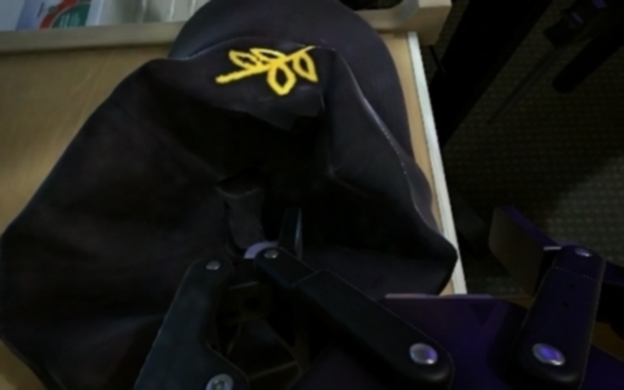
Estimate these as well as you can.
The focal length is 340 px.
3D distance between pixel x=319, y=312 and pixel x=139, y=207: 12.2 centimeters
3D distance between pixel x=347, y=24 and pixel x=558, y=291: 20.0 centimeters
3D distance between pixel x=155, y=187 and pixel x=574, y=24: 32.0 centimeters
viewer distance to pixel x=558, y=291: 8.4 centimeters
estimated depth of pixel x=139, y=207: 16.6 centimeters
pixel x=347, y=24 camera distance: 22.5 centimeters
pixel x=155, y=187 z distance from camera: 16.6 centimeters
lens-to-pixel x=319, y=312 distance: 8.4 centimeters
